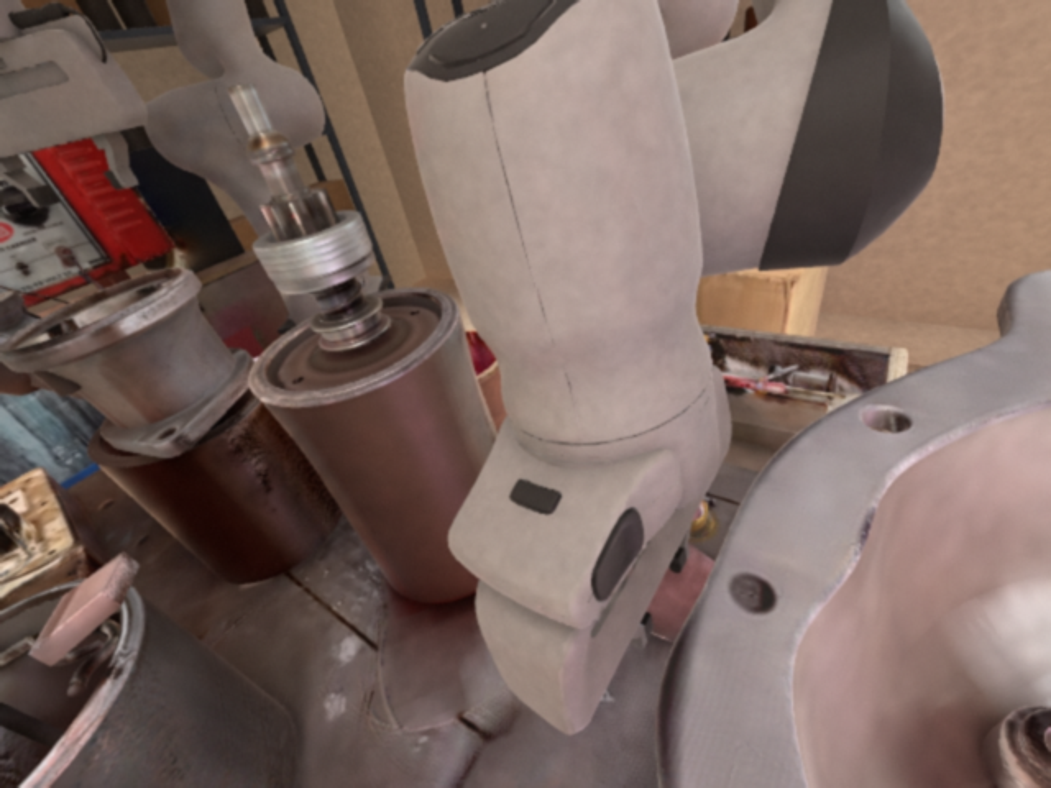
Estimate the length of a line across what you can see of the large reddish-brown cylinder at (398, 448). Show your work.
Actual span ~ 11.7 cm
Endpoints: (333, 496), (480, 390)
Span in pixels = sqrt((480 - 333)**2 + (496 - 390)**2) = 181 px
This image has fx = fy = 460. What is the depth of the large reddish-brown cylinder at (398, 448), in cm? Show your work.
Distance = focal length * actual span / span in pixels = 460 * 11.7 / 181 = 29.7 cm
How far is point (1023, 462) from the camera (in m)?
0.168
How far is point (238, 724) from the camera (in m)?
0.245
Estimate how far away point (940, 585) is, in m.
0.177
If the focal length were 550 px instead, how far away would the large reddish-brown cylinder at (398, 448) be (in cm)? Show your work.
Distance = focal length * actual span / span in pixels = 550 * 11.7 / 181 = 35.6 cm
